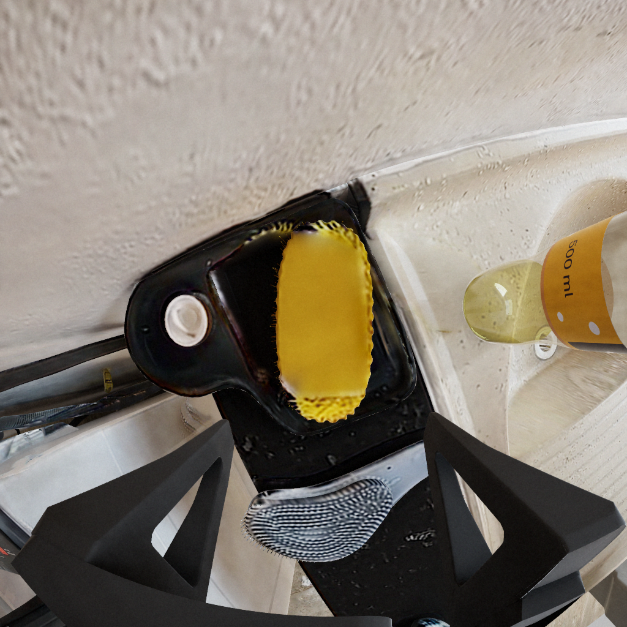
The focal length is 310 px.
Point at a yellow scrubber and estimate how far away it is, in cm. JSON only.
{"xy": [310, 349], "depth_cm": 18.0}
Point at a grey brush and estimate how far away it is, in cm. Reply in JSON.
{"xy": [356, 494], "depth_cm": 19.1}
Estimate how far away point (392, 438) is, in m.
0.222
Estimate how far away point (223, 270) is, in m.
0.228
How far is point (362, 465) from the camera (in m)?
0.222
